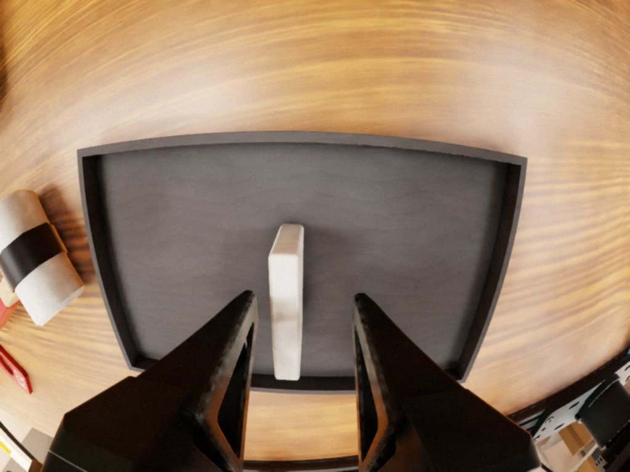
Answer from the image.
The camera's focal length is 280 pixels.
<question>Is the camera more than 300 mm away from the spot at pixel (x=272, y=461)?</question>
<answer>No.</answer>
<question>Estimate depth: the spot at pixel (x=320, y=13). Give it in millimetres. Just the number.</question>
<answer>95</answer>
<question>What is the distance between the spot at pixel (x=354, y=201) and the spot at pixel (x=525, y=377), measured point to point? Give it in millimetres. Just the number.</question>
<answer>208</answer>
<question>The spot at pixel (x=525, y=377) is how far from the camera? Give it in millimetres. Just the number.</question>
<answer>165</answer>
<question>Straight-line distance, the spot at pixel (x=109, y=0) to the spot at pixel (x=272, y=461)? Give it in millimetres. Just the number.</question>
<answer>347</answer>
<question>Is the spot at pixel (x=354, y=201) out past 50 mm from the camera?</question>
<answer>Yes.</answer>
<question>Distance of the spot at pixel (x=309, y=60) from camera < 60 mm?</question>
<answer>No.</answer>
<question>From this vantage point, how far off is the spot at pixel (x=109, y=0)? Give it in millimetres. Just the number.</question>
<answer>85</answer>
